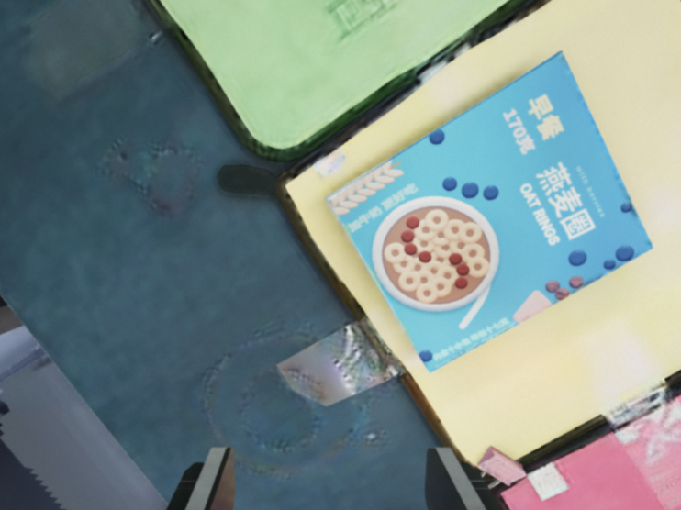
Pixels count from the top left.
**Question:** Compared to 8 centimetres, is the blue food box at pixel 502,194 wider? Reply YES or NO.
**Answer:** YES.

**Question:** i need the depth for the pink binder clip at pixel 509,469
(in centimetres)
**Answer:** Approximately 37.8 centimetres.

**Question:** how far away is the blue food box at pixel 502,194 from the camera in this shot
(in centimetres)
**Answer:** Approximately 30.6 centimetres.

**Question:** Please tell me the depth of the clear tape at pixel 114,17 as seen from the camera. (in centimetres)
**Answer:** Approximately 33.0 centimetres.

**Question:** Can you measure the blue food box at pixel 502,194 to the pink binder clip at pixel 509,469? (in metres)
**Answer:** Approximately 0.213 metres.

